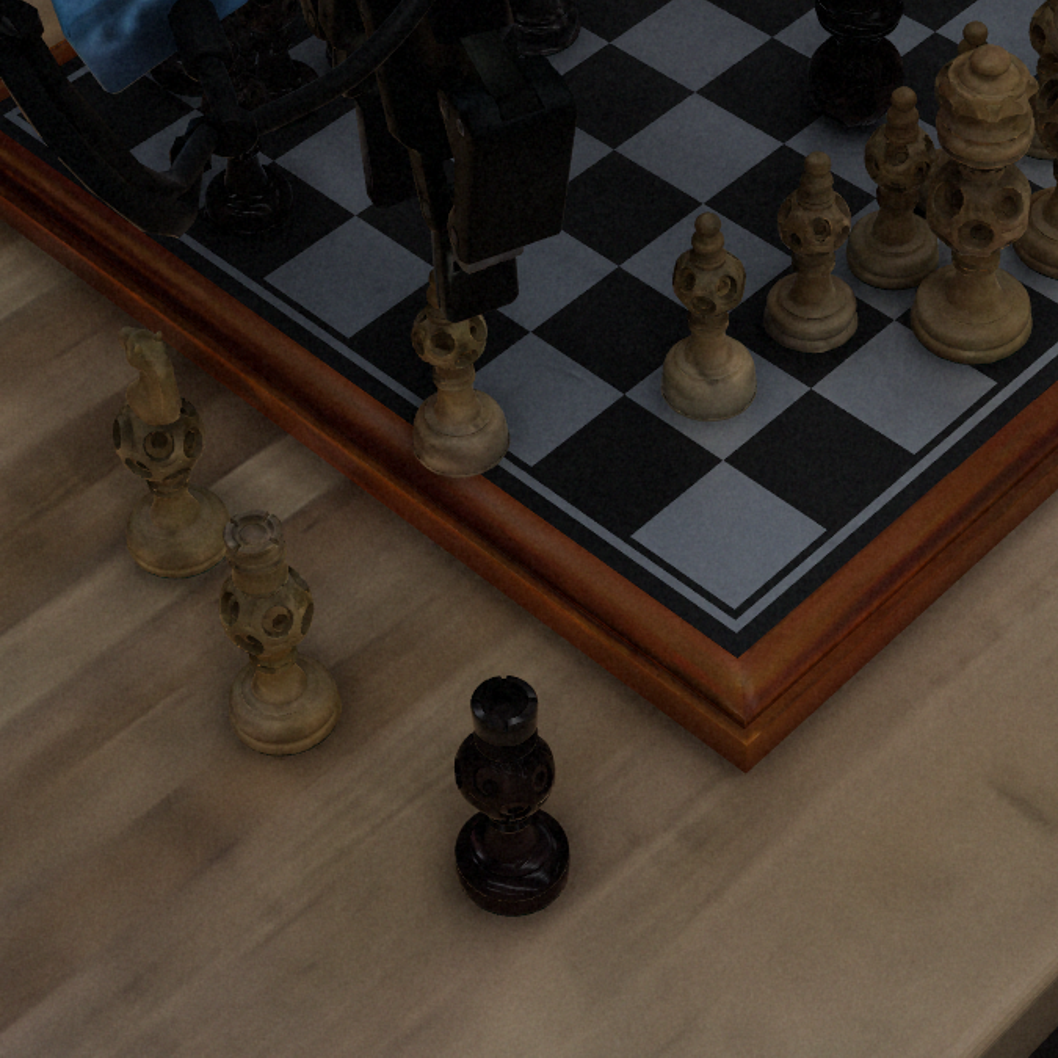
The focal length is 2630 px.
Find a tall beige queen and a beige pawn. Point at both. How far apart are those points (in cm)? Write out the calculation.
Tall beige queen: pixel (966, 318), depth ≈ 79.0 cm
Beige pawn: pixel (696, 378), depth ≈ 77.4 cm
Offset in the image plane ≈ 8.4 cm
Depth offset = 79.0 − 77.4 = 1.6 cm
Total distance = √(offset in the image plane² + depth offset²) = √(8.4² + 1.6²) = 8.6 cm
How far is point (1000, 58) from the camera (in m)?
0.72
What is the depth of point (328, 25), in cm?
67.6
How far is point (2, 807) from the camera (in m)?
0.72
